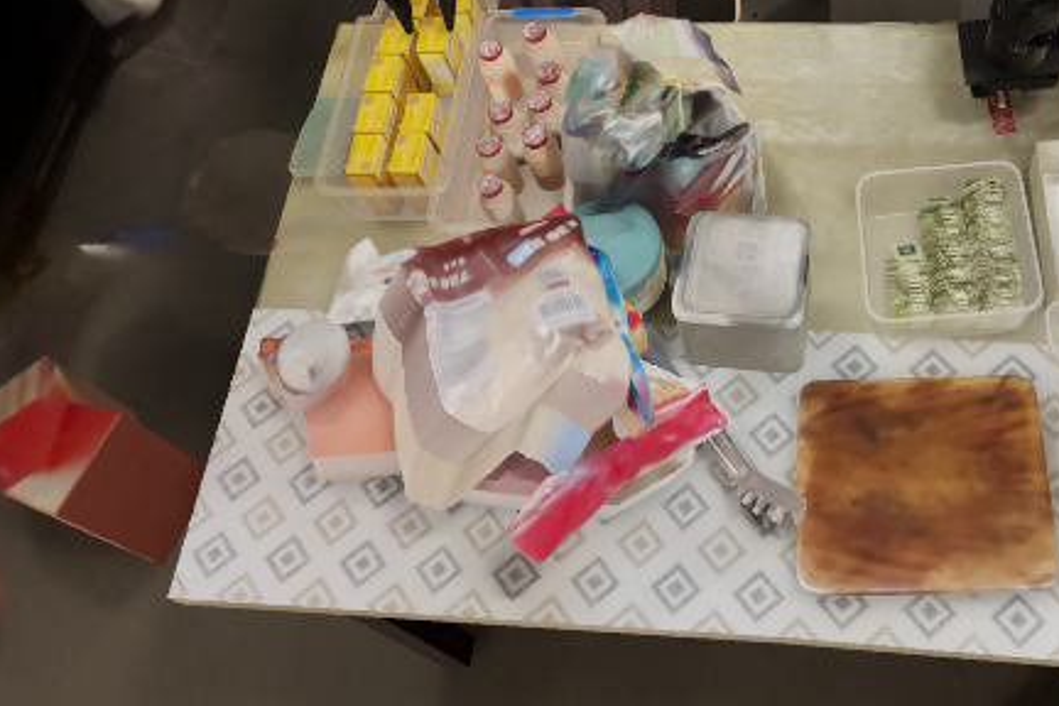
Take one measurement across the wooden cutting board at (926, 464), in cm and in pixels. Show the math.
Physical size ~ 19.4 cm
Edge pixels: (924, 377), (929, 595)
Size in pixels = sqrt((929 - 924)**2 + (595 - 377)**2) = 218 px
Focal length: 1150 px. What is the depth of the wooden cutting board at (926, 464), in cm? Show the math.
Distance from the camera = focal length * physical size / size in pixels = 1150 * 19.4 / 218 = 102.3 cm
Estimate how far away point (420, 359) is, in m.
0.93
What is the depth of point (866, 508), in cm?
99.9
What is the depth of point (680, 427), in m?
0.94
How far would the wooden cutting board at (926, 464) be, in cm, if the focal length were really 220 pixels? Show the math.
Distance from the camera = focal length * physical size / size in pixels = 220 * 19.4 / 218 = 19.6 cm
